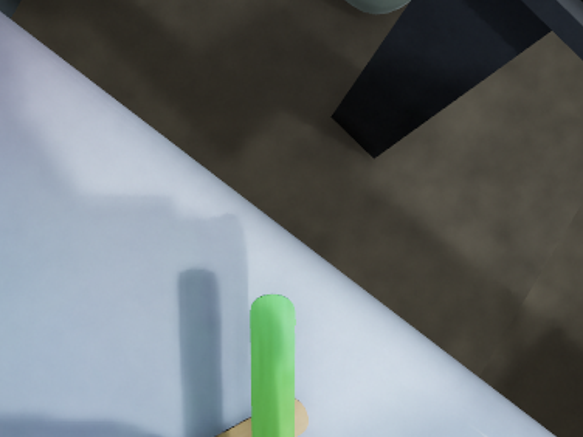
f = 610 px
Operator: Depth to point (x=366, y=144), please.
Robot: The camera is 526 mm from point (x=366, y=144).
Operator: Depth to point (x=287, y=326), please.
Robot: The camera is 158 mm from point (x=287, y=326).
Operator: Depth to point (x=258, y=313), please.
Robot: The camera is 158 mm from point (x=258, y=313).
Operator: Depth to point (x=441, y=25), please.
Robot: The camera is 304 mm from point (x=441, y=25).
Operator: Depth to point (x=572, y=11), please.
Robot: The camera is 201 mm from point (x=572, y=11).
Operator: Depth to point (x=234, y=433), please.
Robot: The camera is 183 mm from point (x=234, y=433).
